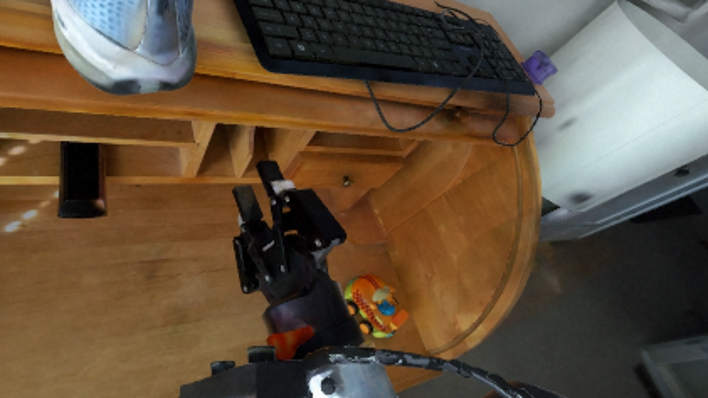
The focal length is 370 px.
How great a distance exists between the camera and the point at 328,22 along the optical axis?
371 mm

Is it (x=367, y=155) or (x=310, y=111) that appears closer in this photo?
(x=310, y=111)

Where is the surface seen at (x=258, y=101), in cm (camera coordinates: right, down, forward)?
(-9.8, -9.8, 35.0)

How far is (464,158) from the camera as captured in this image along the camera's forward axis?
2.283 ft

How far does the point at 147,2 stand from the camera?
0.586 ft

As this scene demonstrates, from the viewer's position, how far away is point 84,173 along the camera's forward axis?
0.40 metres

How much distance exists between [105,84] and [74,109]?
0.09m

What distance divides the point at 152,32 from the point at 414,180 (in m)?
0.64

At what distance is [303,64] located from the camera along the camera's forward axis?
324mm

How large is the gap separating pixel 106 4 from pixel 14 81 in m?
0.13

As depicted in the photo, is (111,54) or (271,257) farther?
(271,257)

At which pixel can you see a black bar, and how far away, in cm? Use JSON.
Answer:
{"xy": [83, 177], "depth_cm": 39.7}

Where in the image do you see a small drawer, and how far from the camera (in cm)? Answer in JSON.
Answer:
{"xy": [325, 172], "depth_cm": 58.4}

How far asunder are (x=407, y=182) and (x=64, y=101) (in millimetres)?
646

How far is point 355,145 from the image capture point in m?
0.59

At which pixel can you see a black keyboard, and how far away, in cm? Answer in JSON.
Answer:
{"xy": [271, 15], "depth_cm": 32.5}

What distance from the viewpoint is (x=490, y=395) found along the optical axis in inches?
9.77

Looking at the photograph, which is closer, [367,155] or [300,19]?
[300,19]

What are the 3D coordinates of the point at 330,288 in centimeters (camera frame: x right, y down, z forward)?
(-2.3, 7.2, 29.9)

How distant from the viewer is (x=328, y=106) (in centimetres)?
40.3

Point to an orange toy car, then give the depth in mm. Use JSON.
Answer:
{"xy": [387, 309], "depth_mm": 711}
